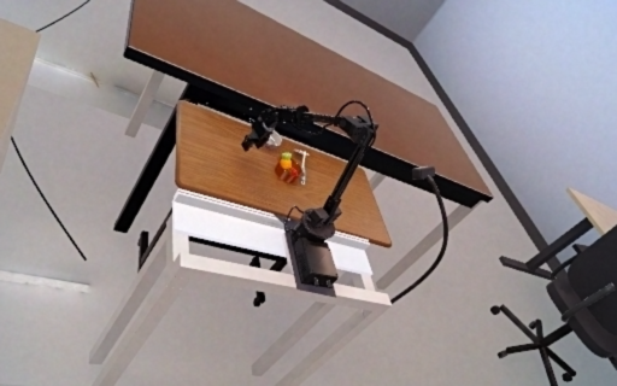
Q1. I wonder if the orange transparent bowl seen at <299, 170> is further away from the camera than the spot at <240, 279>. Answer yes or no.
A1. Yes.

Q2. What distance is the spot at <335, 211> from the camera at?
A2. 1.30 m.

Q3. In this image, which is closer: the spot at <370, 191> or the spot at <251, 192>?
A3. The spot at <251, 192>.

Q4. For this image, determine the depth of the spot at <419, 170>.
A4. 1.20 m.

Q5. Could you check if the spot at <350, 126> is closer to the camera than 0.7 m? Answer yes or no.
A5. No.

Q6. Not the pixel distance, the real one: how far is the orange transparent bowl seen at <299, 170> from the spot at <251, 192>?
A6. 0.23 m.

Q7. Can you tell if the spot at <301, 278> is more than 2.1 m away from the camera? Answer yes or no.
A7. No.

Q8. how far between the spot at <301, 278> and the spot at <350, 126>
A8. 0.40 m.

